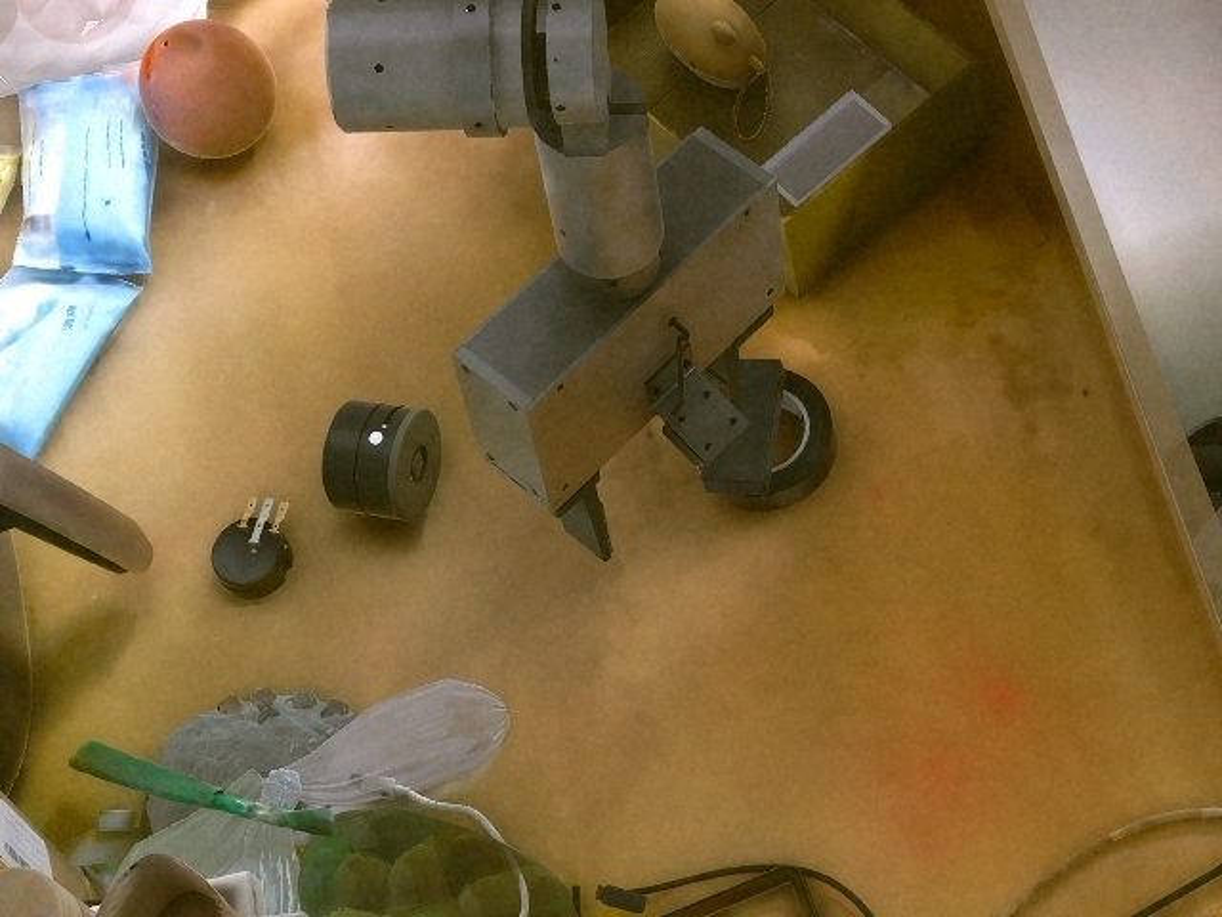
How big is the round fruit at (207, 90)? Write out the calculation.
True size ≈ 7.3 cm
Edge pixels: (207, 19), (207, 158)
Size in pixels = 158 - 19 = 139 px
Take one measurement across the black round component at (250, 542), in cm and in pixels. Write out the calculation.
True size ≈ 4.6 cm
Edge pixels: (246, 506), (256, 597)
Size in pixels = √((256 - 246)² + (597 - 506)²) = 92 px
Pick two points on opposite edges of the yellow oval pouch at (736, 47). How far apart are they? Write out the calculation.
True size ≈ 3.9 cm
Edge pixels: (698, 76), (759, 30)
Size in pixels = √((759 - 698)² + (76 - 30)²) = 76 px
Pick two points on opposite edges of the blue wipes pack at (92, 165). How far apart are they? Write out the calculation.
True size ≈ 7.1 cm
Edge pixels: (23, 164), (156, 167)
Size in pixels = √((156 - 23)² + (167 - 164)²) = 133 px
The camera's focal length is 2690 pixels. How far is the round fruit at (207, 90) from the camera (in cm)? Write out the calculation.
Distance from the camera = focal length × true size / size in pixels = 2690 × 7.3 / 139 = 141.3 cm
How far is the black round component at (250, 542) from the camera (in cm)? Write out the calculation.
Distance from the camera = focal length × true size / size in pixels = 2690 × 4.6 / 92 = 134.5 cm
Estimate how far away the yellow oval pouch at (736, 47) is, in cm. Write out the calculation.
Distance from the camera = focal length × true size / size in pixels = 2690 × 3.9 / 76 = 138.0 cm
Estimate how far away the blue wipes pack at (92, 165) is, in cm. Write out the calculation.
Distance from the camera = focal length × true size / size in pixels = 2690 × 7.1 / 133 = 143.6 cm
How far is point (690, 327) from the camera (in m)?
1.130
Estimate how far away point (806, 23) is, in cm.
141.1
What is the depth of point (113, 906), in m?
1.077
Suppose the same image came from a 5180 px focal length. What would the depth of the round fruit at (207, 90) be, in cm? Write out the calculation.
Distance from the camera = focal length × true size / size in pixels = 5180 × 7.3 / 139 = 272.0 cm
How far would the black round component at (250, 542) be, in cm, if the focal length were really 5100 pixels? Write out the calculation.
Distance from the camera = focal length × true size / size in pixels = 5100 × 4.6 / 92 = 255.0 cm
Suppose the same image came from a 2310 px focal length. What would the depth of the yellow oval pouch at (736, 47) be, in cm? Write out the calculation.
Distance from the camera = focal length × true size / size in pixels = 2310 × 3.9 / 76 = 118.5 cm
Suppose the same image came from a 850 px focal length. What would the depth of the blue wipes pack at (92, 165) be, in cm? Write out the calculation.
Distance from the camera = focal length × true size / size in pixels = 850 × 7.1 / 133 = 45.4 cm
